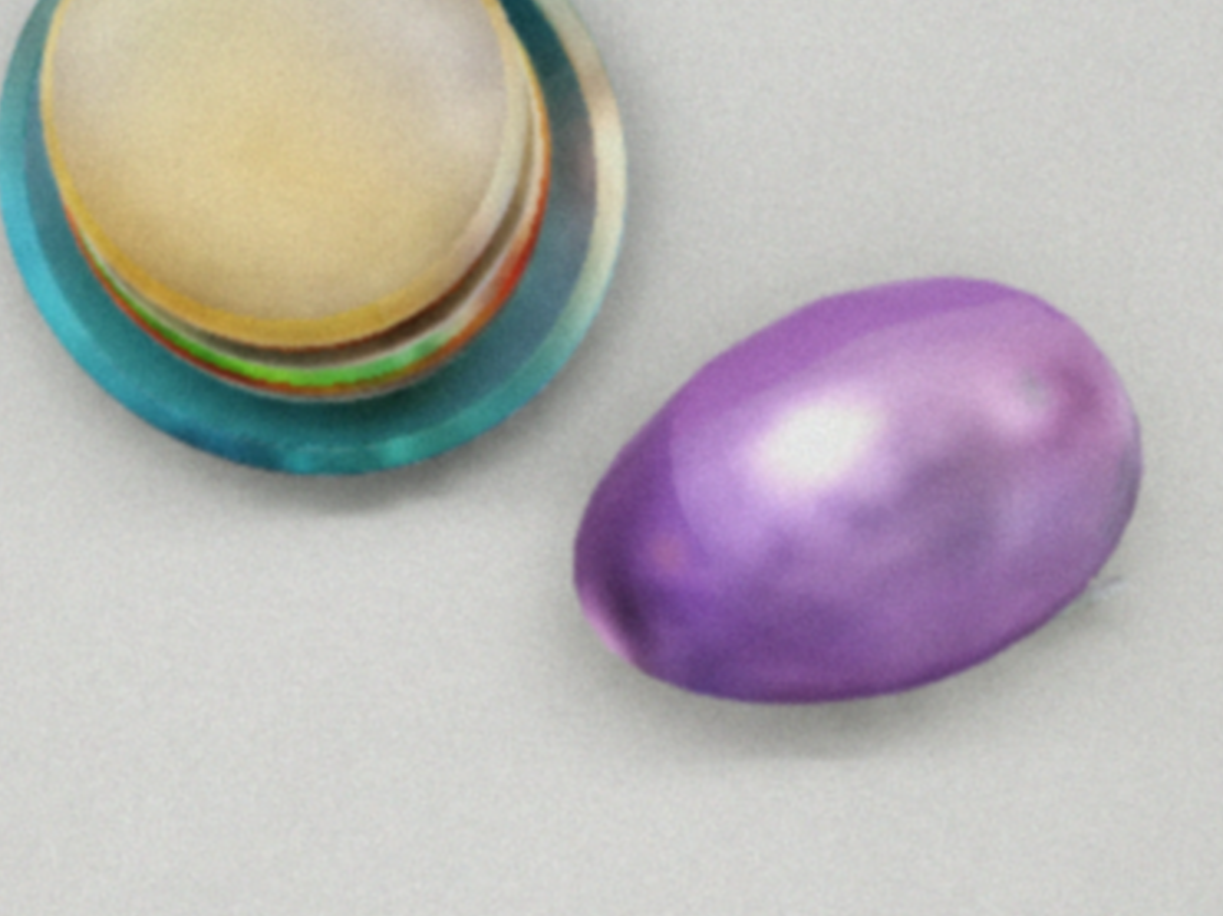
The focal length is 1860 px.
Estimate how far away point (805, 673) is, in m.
0.271
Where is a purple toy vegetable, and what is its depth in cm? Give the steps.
Position in the image: (885, 456)
Opposite edges: (597, 632), (1117, 372)
Size in the image = sqrt((1117 - 597)**2 + (632 - 372)**2) = 581 px
Physical size ~ 8.2 cm
Distance = focal length * physical size / size in the image = 1860 * 8.2 / 581 = 26.3 cm
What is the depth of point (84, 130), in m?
0.244
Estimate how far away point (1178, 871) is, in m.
0.317
